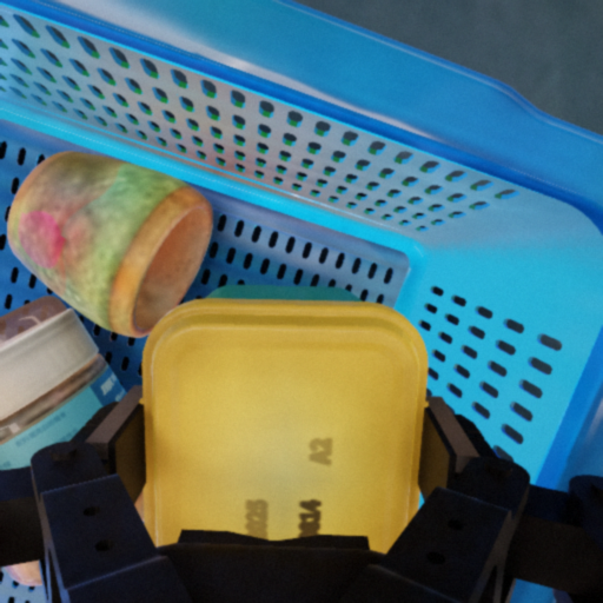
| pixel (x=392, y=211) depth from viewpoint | 19.0 cm |
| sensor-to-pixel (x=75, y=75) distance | 14.9 cm |
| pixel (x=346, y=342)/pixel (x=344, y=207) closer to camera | pixel (x=346, y=342) |
